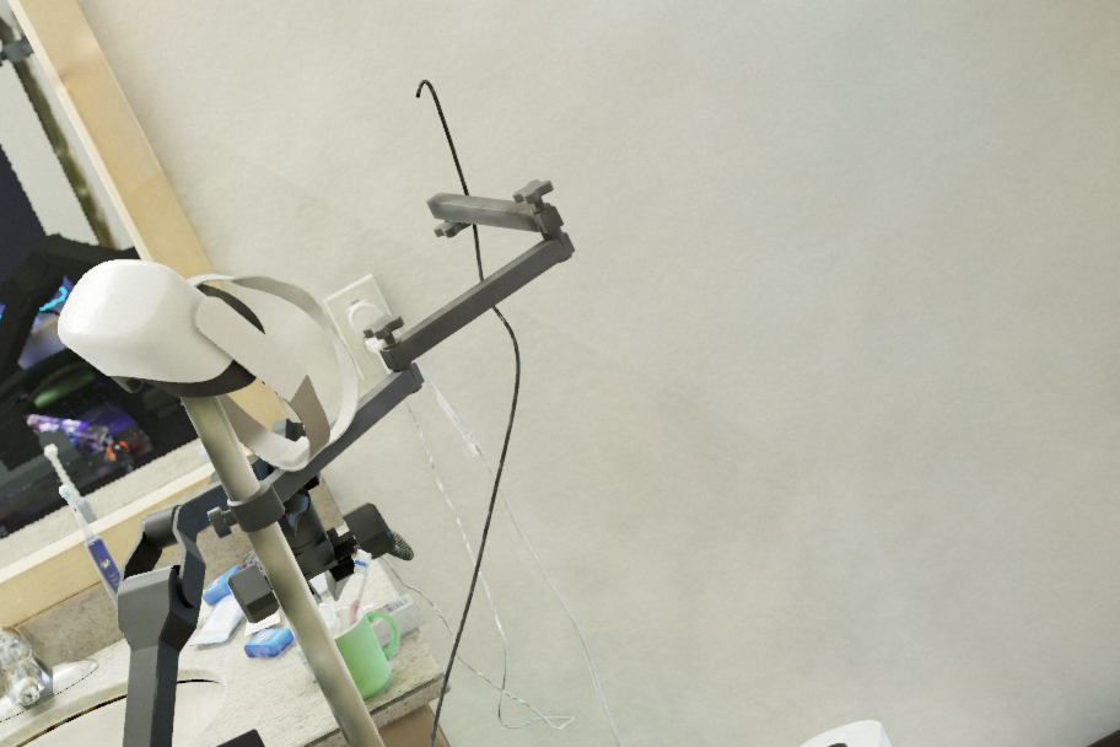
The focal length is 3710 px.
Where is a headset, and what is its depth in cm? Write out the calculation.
Pixel: (128, 297)
Opposite edges: (86, 273), (356, 411)
Size in the image = √((356 - 86)² + (411 - 273)²) = 303 px
True size ≈ 27.9 cm
Distance = focal length × true size / size in the image = 3710 × 27.9 / 303 = 341.6 cm
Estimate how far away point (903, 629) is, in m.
4.761
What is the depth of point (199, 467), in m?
4.487
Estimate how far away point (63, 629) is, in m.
4.501
